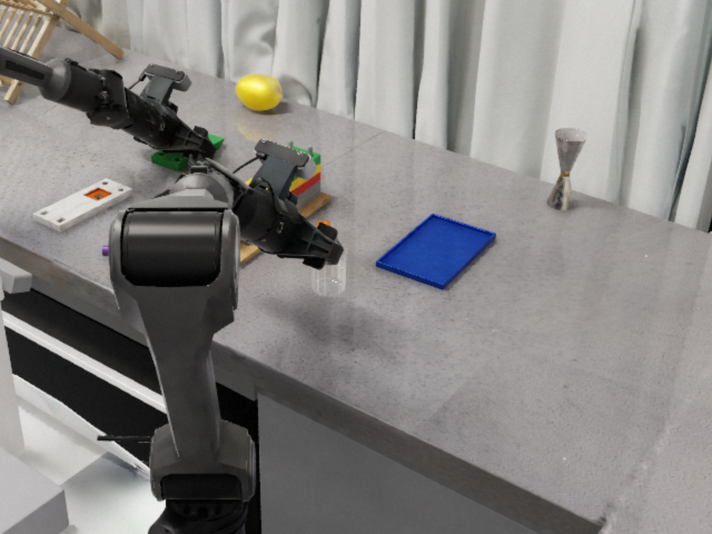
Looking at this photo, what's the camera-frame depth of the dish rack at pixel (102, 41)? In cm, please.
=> 192
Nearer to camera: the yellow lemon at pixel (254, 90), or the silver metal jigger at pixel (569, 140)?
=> silver metal jigger
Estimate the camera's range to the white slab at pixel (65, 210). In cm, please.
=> 144
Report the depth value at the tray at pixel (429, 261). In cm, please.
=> 137
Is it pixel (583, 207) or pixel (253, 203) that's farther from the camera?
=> pixel (583, 207)
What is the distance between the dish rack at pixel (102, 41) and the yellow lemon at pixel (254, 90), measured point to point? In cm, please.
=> 37
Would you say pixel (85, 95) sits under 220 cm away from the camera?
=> Yep.
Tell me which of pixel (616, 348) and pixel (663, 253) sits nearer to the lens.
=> pixel (616, 348)
